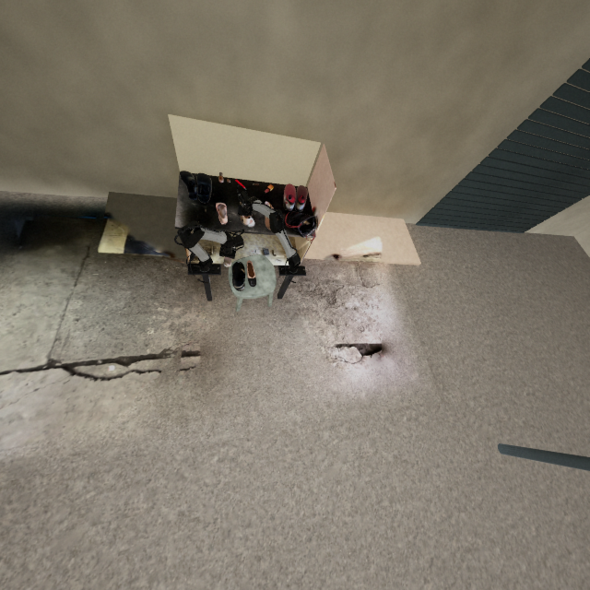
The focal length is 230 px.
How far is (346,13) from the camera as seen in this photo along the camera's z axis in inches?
51.99

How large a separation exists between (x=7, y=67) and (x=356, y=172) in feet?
8.21

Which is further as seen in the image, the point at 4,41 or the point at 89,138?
the point at 89,138

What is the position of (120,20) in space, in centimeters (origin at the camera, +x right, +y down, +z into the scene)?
(-94.0, -147.5, 123.6)

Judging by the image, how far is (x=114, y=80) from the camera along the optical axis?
1.45 m

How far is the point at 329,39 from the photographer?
1.41m

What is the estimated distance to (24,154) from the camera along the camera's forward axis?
1.77 meters

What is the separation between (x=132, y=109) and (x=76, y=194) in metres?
1.11

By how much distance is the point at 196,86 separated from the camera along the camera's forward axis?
5.026 ft

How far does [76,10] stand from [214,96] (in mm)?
704

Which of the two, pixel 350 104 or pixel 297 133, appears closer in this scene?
pixel 350 104

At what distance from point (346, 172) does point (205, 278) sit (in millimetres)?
1742

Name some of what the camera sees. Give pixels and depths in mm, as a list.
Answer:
- black bag (305, 229): 1918 mm
- dark shoes (206, 189): 1848 mm
- pale green stool (267, 280): 1834 mm

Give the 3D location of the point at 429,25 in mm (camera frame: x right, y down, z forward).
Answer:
(824, -1656, 1412)

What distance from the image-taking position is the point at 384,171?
7.732 ft

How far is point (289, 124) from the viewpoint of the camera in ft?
6.00

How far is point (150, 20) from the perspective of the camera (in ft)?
4.10

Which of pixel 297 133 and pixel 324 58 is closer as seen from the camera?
pixel 324 58
